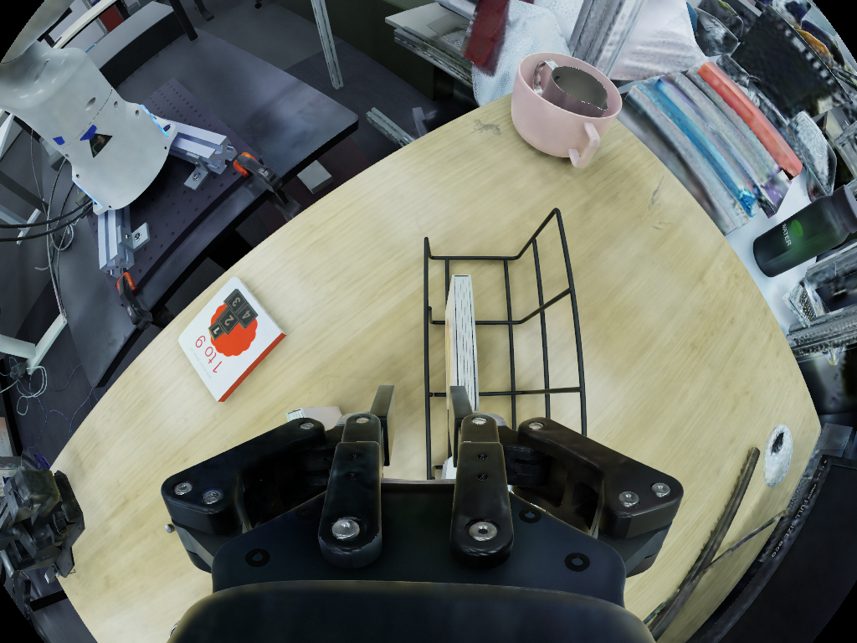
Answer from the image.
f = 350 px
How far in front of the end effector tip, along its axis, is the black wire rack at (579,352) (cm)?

Looks like 5.3 centimetres.

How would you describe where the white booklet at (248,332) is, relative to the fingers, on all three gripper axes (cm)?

17.4 centimetres to the left, 0.2 centimetres up and 15.3 centimetres forward in the gripper frame.

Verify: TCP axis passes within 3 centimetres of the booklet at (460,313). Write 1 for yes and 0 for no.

0

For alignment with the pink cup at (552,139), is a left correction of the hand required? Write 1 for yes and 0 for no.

0

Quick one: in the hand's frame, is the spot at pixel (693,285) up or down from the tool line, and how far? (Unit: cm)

The TCP, moving up or down in the gripper's frame to center on the spot at pixel (693,285), needs to go 5.2 centimetres up.

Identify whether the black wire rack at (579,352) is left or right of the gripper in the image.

Right, no doubt.

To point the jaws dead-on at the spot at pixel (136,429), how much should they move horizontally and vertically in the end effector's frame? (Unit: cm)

The in-plane displacement from the gripper axis to the spot at pixel (136,429) amounts to 34.4 centimetres to the left and 11.1 centimetres down.

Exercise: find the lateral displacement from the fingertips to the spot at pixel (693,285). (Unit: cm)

My estimate is 33.2 centimetres to the right.

